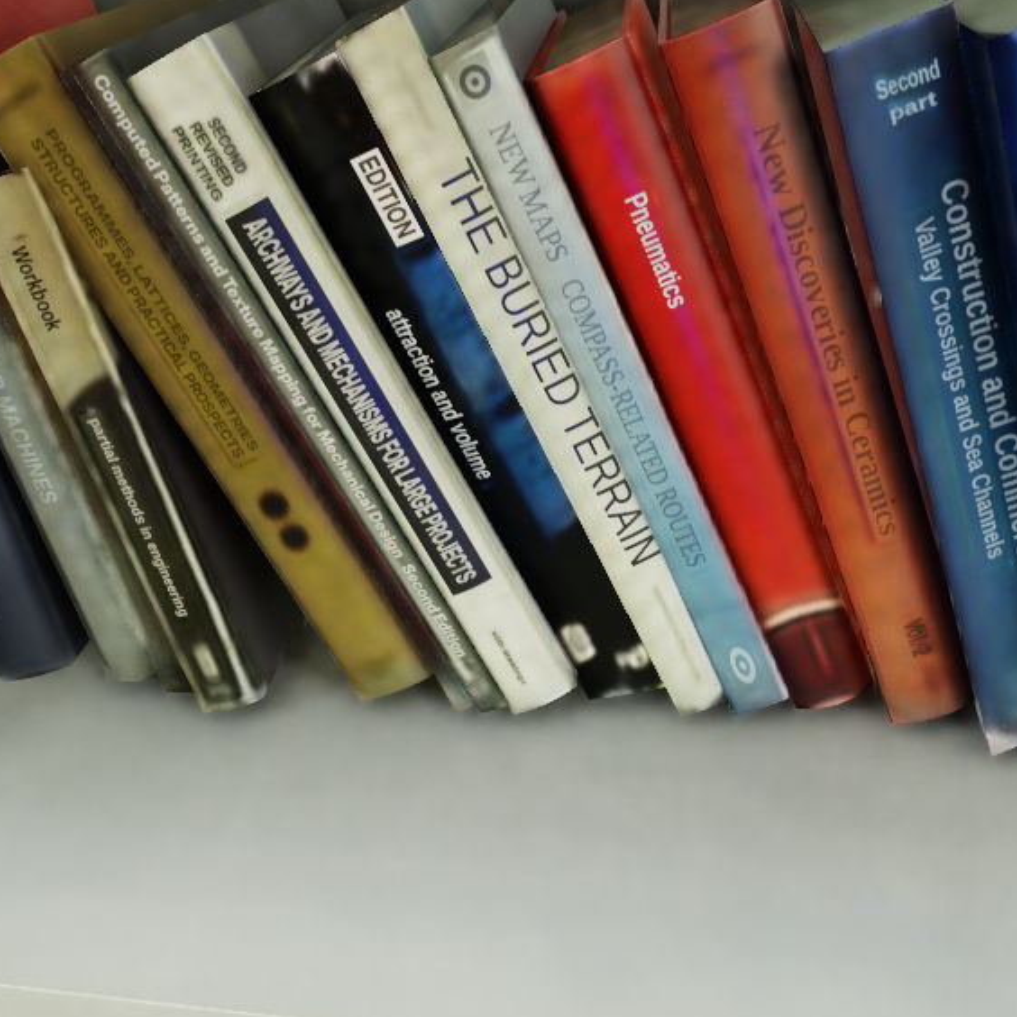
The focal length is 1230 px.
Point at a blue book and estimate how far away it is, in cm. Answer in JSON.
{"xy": [994, 532], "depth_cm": 36.5}
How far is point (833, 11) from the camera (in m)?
0.366
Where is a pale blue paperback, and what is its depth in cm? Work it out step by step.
Pixel: (668, 503)
Opposite edges: (481, 5), (691, 620)
Span in pixels = sqrt((691 - 481)**2 + (620 - 5)**2) = 650 px
Real span ~ 19.9 cm
Depth = focal length * real span / span in pixels = 1230 * 19.9 / 650 = 37.7 cm
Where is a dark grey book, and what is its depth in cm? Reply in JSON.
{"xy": [305, 401], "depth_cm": 37.6}
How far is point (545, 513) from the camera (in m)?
0.394
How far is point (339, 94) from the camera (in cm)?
33.5
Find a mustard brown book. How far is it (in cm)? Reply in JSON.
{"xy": [204, 388], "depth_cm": 38.3}
